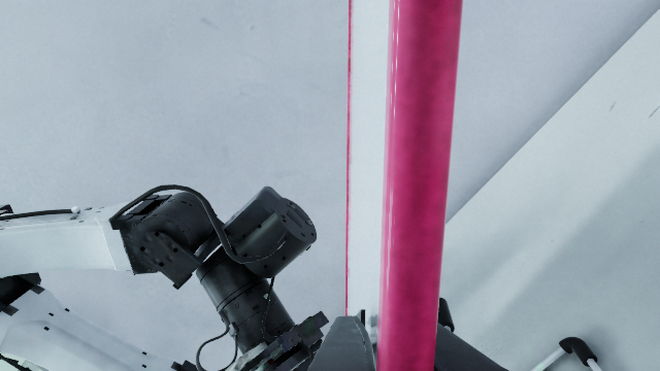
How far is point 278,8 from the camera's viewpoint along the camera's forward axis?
535 millimetres

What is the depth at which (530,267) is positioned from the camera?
39.1 centimetres

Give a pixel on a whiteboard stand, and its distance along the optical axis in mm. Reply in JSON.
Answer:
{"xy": [574, 347], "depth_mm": 285}

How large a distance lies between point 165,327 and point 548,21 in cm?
72.8

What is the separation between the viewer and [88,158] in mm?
613

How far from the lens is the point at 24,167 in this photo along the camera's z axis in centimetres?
62.6

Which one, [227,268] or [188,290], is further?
[188,290]

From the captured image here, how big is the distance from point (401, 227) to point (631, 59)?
57.3 cm

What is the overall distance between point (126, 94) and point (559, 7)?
577mm

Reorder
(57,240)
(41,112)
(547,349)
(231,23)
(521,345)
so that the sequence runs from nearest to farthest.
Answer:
(547,349), (521,345), (57,240), (231,23), (41,112)

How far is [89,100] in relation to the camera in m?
0.58

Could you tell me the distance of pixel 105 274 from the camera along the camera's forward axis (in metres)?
0.68

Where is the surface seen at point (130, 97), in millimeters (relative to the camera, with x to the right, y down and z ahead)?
(-276, -122, 579)

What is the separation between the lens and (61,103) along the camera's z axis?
0.59 m

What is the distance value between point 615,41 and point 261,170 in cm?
49.0

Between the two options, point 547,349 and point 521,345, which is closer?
point 547,349

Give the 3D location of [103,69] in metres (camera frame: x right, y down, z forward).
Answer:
(-0.308, -0.158, 0.570)

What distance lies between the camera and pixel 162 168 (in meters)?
0.61
